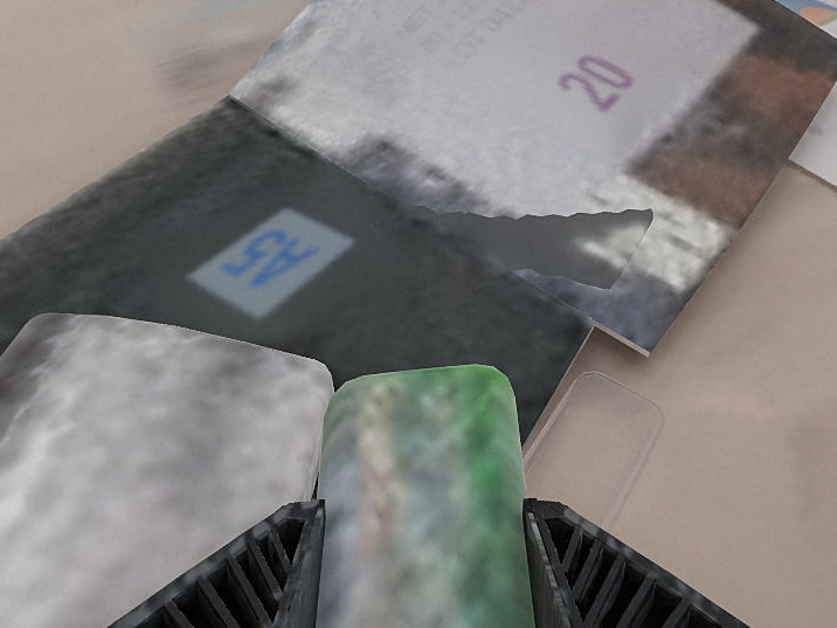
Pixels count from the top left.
Seen from the camera, the open booklet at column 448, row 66 lies at a depth of 24.5 cm.
Relative to the jaws, the side-to-side position of the open booklet is 1.4 cm right.
